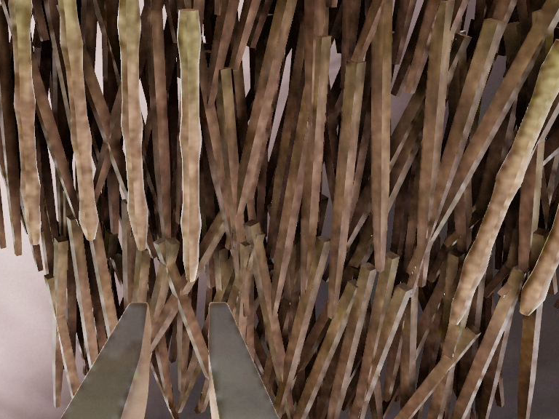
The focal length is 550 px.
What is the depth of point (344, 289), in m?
0.180
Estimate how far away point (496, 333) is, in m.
0.173
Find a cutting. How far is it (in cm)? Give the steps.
Pixel: (190, 110)
Edges: (189, 8), (190, 282)
Apparent span = sqrt((190 - 189)^2 + (282 - 8)^2) = 274 px
Real span: about 8.4 cm
Distance from the camera = focal length * real span / apparent span = 550 * 8.4 / 274 = 16.9 cm
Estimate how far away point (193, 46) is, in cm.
14.6
